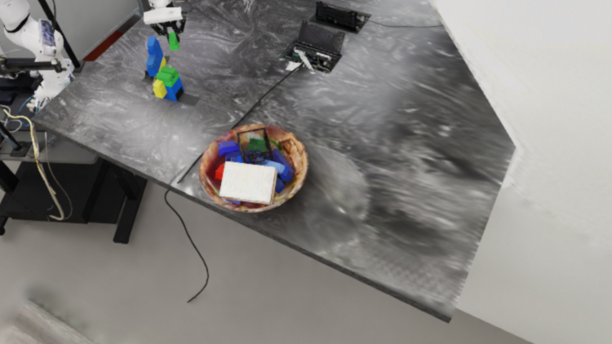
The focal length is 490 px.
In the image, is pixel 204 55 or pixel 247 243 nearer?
pixel 204 55

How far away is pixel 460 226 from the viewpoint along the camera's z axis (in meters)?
1.516

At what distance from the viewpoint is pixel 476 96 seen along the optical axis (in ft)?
6.004

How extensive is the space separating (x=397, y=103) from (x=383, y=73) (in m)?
0.162

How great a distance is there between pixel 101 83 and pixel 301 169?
3.181ft

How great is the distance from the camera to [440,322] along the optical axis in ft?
7.632

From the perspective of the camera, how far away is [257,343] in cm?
228.8

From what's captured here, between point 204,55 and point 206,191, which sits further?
point 204,55

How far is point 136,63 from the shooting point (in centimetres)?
202.6

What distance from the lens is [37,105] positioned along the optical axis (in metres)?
2.066

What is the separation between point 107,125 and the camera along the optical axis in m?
1.824

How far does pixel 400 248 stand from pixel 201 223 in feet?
4.875

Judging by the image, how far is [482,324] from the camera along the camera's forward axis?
2.314 meters

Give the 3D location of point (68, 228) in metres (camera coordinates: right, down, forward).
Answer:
(-1.347, 0.321, 2.699)

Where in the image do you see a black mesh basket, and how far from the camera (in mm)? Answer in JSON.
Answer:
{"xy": [268, 141], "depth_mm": 1638}

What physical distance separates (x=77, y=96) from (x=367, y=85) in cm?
114.9

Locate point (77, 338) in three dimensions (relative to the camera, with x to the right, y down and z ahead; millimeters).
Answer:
(-1113, 815, 2322)

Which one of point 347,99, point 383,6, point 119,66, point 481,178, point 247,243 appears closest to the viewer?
point 481,178
